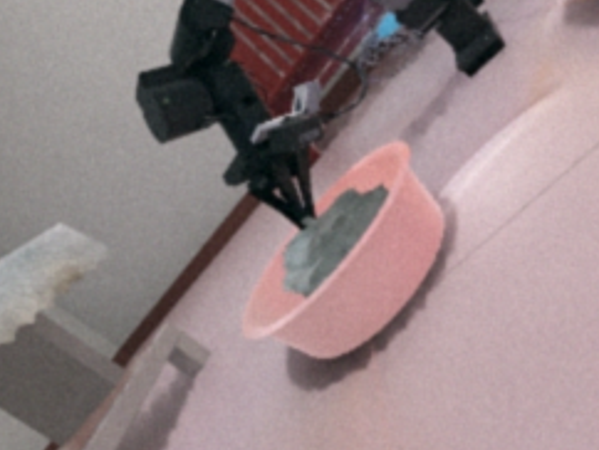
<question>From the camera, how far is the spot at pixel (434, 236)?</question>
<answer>Roughly 0.400 metres</answer>
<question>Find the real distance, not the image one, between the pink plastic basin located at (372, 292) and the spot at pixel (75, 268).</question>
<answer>Roughly 0.614 metres</answer>
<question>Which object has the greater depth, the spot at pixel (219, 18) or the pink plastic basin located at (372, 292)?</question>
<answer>The spot at pixel (219, 18)</answer>
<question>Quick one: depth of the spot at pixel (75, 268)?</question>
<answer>Roughly 0.750 metres</answer>
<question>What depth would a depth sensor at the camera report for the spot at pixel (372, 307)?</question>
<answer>Roughly 0.373 metres</answer>
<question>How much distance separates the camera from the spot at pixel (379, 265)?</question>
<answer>Roughly 0.364 metres</answer>
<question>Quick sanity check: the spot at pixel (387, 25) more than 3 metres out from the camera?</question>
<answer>No</answer>
